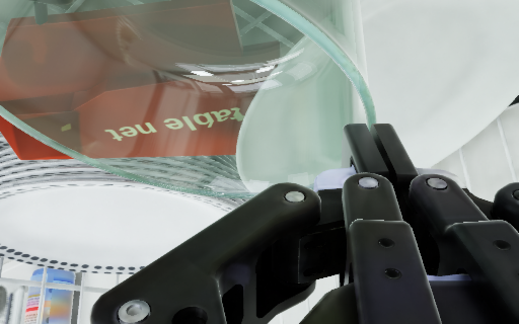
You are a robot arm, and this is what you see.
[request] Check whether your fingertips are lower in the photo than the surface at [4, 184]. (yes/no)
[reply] No.
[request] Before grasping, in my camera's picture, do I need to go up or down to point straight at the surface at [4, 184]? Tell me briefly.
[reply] Looks like down.
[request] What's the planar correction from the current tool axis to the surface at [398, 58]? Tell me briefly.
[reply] Shift 2.0 inches right and 0.7 inches down.
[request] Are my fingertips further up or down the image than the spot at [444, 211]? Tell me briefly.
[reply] The fingertips are further up in the image.
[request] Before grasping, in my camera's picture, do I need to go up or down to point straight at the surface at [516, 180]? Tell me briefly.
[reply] Looks like down.
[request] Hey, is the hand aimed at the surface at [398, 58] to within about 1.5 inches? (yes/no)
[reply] no
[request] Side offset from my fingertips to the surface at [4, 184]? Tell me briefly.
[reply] I'd say 8.7 inches left.
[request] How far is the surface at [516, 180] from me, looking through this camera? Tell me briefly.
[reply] Around 15.5 inches.
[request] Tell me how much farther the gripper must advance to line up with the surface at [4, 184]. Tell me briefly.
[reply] 6.9 inches more.
